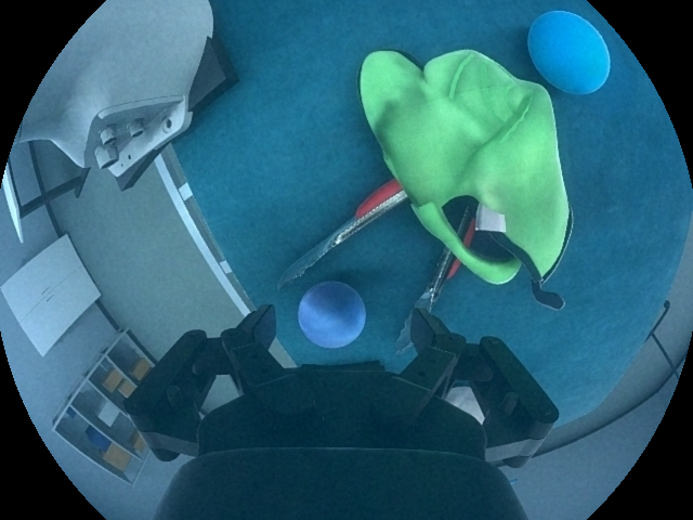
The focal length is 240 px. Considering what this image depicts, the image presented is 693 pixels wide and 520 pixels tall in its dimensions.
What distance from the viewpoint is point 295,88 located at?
0.490 feet

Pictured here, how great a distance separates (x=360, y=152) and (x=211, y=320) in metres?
1.75

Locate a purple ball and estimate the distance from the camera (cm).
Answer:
(335, 315), 18.8 cm

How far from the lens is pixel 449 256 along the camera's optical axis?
0.18 metres

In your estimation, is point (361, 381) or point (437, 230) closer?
point (361, 381)

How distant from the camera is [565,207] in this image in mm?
118

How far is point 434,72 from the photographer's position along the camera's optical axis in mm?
104

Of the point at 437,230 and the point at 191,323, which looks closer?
the point at 437,230

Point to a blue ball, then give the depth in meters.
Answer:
(547, 70), 0.083 meters

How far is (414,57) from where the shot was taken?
0.12 metres

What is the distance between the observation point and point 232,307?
55.00 inches

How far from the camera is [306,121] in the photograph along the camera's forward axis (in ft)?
0.53

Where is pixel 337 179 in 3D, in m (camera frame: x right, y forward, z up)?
(-0.007, 0.183, 0.063)

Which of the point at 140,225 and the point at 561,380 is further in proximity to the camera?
the point at 140,225

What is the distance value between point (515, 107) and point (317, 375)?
165mm

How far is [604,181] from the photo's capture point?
127 millimetres

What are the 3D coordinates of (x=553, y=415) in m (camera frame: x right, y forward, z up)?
(0.063, 0.044, -0.047)

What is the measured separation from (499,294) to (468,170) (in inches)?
5.89

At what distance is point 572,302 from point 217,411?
33.9 centimetres
